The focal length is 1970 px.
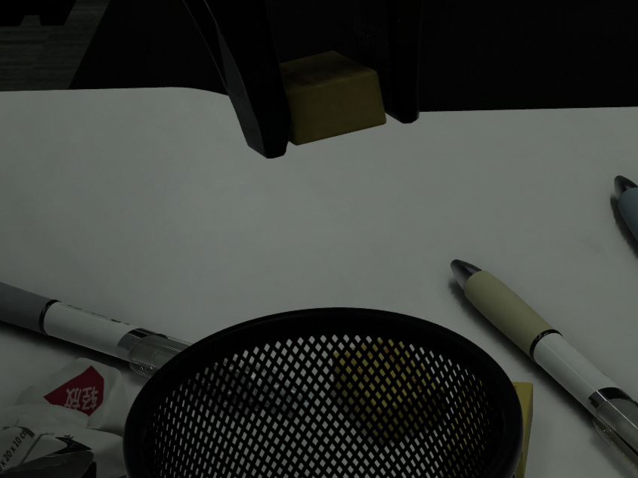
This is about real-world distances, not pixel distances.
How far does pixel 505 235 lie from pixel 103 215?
0.461ft

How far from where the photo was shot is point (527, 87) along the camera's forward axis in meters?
0.811

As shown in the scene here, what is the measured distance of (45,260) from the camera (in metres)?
0.664

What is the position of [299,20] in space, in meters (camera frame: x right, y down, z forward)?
(-0.009, -0.098, 0.880)

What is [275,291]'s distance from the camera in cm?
63.8

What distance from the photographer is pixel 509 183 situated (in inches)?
26.99

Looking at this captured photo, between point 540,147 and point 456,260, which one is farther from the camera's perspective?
point 540,147

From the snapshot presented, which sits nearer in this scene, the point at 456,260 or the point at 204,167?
the point at 456,260

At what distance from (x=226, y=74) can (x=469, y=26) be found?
442 mm

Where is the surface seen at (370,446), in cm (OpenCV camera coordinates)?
(1.2, 4.9, 45.9)

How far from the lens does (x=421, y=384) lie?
0.443m

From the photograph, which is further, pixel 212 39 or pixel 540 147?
pixel 540 147

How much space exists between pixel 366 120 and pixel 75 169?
0.306 meters

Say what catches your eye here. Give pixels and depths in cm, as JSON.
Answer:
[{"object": "black mesh pen holder", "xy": [142, 459], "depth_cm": 40.1}, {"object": "grey grip pen", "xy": [141, 353], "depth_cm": 59.9}, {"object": "white crumpled waste paper", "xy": [35, 443], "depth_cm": 53.6}]

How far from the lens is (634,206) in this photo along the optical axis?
0.646m

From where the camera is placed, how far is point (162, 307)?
63.5 centimetres

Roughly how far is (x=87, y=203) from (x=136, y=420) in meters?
0.292

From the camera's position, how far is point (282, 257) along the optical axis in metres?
0.655
